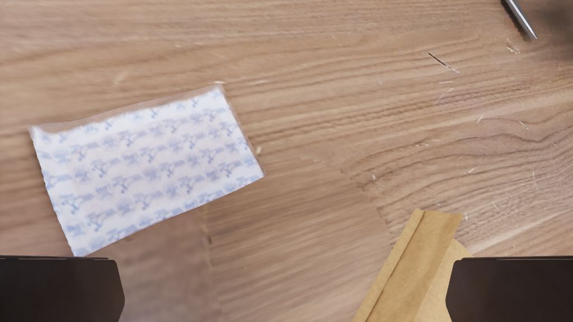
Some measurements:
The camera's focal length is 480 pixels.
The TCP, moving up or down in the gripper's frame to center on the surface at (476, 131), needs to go 126 mm down.
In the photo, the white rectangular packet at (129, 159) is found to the left of the gripper.
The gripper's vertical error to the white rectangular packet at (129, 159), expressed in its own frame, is 68 mm down.
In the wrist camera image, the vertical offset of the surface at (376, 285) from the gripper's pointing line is 167 mm down.
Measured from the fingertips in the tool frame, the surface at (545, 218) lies 237 mm right, 197 mm down and 281 mm forward.
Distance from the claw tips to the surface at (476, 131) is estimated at 383 mm.
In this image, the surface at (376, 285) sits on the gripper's right.
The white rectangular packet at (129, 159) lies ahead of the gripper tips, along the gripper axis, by 165 mm.
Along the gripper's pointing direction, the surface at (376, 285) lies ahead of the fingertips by 166 mm.
